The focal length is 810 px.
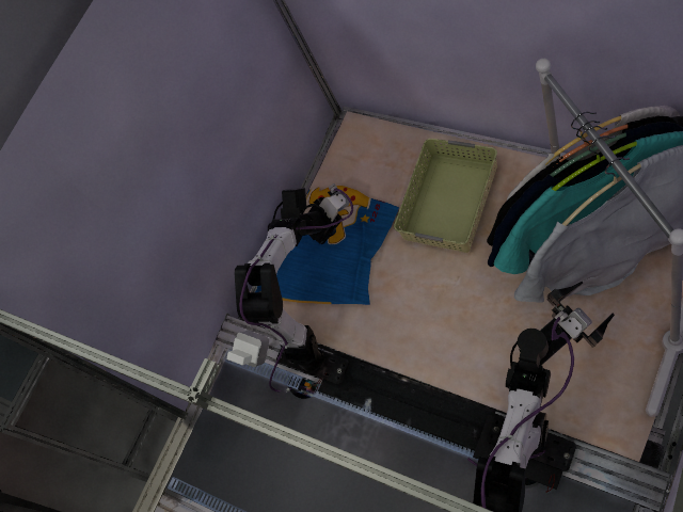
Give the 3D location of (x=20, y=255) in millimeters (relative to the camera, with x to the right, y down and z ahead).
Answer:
(-634, -1, 1593)

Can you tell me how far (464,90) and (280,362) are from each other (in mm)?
895

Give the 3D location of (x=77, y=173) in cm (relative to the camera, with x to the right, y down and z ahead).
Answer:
(-55.1, -17.3, 168.1)

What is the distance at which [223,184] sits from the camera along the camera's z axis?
2153mm

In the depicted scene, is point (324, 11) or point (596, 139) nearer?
point (596, 139)

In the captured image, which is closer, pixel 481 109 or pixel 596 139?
pixel 596 139

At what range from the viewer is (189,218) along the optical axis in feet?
6.763

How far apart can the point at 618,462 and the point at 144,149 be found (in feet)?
4.289

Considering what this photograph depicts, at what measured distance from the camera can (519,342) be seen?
1662 millimetres

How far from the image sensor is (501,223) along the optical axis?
70.78 inches

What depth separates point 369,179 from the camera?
7.796ft

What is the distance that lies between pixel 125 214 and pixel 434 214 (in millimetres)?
863

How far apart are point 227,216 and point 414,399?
0.707 metres

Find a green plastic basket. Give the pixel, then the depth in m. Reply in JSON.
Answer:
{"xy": [453, 213], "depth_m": 2.243}

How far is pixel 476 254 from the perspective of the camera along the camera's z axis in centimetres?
217.4

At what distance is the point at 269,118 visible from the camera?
2.265 metres

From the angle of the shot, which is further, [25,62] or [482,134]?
[482,134]

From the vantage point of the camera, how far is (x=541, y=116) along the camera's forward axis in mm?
2144
